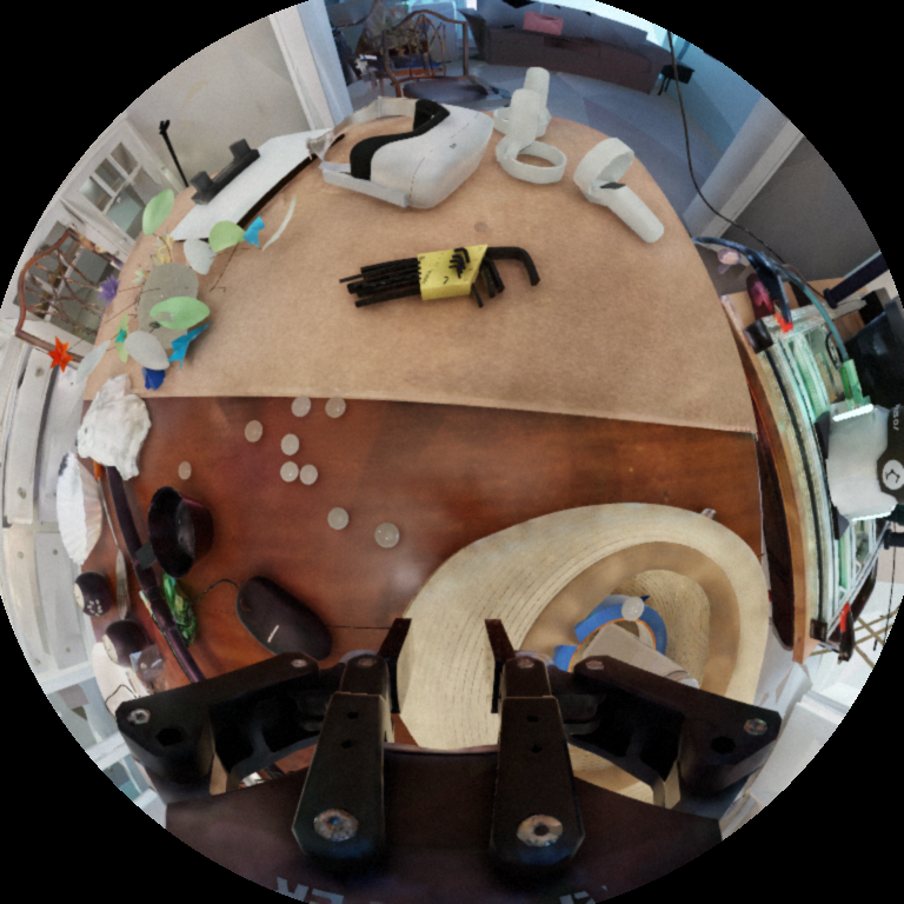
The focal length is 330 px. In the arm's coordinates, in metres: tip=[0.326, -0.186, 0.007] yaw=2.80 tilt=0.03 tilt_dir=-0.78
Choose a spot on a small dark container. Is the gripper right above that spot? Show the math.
Small dark container: at (192, 518)
Where the gripper would land: (451, 597)
Gap right in the image ~ -0.241 m
Gap up in the image ~ 0.032 m
Image right, in the arm's axes = (cos(yaw), sin(yaw)) = (cos(2.80), sin(2.80)) = (-0.942, 0.335)
Image up, in the arm's axes = (-sin(yaw), cos(yaw)) = (-0.335, -0.942)
Move = gap right * image right + gap up * image up = -0.241 * (-0.942, 0.335) + 0.032 * (-0.335, -0.942) = (0.216, -0.111) m
Goal = tip + move = (0.326, -0.186) + (0.216, -0.111) = (0.542, -0.297) m
Length of the move = sqrt(0.216**2 + (-0.111)**2) = 0.243 m
Lined up (within 0.02 m)? 0.243 >= 0.02, so no
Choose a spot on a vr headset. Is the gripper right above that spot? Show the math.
Vr headset: at (419, 158)
Where the gripper would land: (451, 597)
Gap right in the image ~ -0.032 m
Gap up in the image ~ 0.385 m
Image right, in the arm's axes = (cos(yaw), sin(yaw)) = (cos(2.80), sin(2.80)) = (-0.942, 0.335)
Image up, in the arm's axes = (-sin(yaw), cos(yaw)) = (-0.335, -0.942)
Move = gap right * image right + gap up * image up = -0.032 * (-0.942, 0.335) + 0.385 * (-0.335, -0.942) = (-0.099, -0.373) m
Goal = tip + move = (0.326, -0.186) + (-0.099, -0.373) = (0.227, -0.559) m
Length of the move = sqrt((-0.099)**2 + (-0.373)**2) = 0.386 m
Lined up (within 0.02 m)? 0.386 >= 0.02, so no
